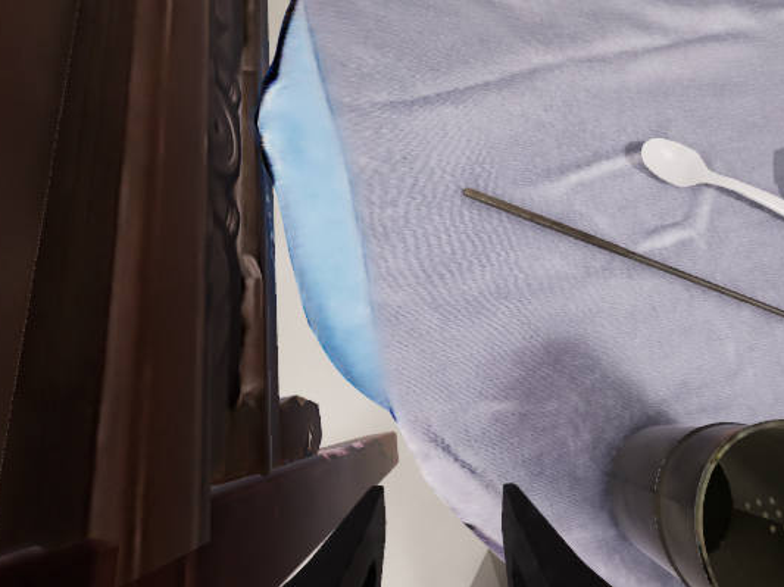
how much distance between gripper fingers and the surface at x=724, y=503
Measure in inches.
Approx. 9 in
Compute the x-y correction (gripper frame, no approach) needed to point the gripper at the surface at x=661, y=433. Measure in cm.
Right 13 cm, down 6 cm
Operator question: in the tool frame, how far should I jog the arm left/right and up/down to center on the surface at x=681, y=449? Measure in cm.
Right 11 cm, down 5 cm
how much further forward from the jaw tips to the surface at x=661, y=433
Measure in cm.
Approx. 11 cm
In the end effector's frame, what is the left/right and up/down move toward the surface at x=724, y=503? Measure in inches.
Right 7 in, down 5 in
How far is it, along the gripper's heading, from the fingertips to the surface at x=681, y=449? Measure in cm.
Approx. 8 cm
